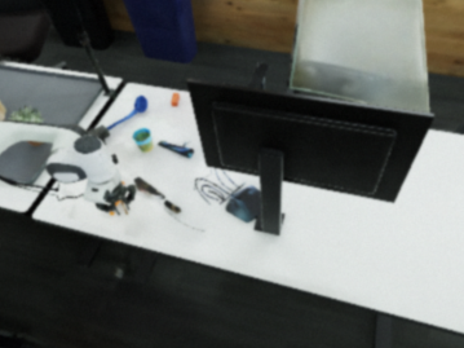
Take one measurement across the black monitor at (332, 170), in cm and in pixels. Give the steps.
Real size ≈ 53.8 cm
Edges: (203, 152), (404, 181)
Apparent size = sqrt((404 - 203)^2 + (181 - 152)^2) = 203 px
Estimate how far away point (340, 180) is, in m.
0.95
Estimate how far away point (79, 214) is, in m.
1.34
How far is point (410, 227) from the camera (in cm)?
122.3
